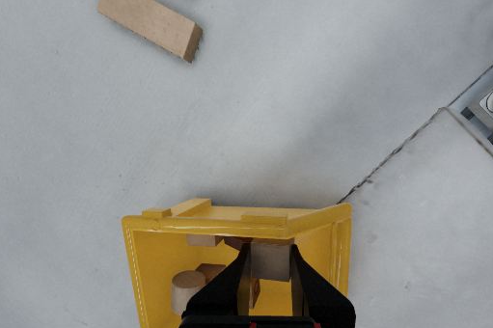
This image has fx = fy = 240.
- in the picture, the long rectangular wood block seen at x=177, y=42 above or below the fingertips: above
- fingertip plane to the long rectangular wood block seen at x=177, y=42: 2.3 inches
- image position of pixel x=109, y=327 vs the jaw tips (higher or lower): lower
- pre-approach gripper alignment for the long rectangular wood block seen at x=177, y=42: left by 3.2 inches, up by 6.7 inches
